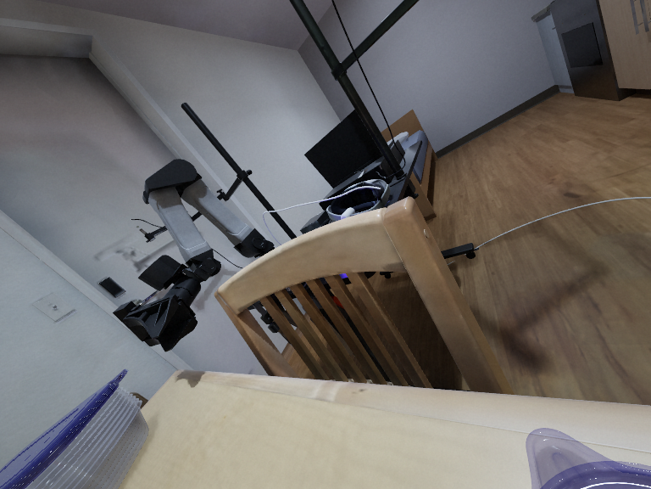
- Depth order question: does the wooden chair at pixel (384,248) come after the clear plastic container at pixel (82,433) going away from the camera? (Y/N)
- N
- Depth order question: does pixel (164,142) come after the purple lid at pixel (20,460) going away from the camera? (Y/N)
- Y
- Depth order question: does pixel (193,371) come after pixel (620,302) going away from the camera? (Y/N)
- N
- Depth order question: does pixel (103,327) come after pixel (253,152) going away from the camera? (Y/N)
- N
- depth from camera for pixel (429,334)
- Estimated at 110.2 centimeters.
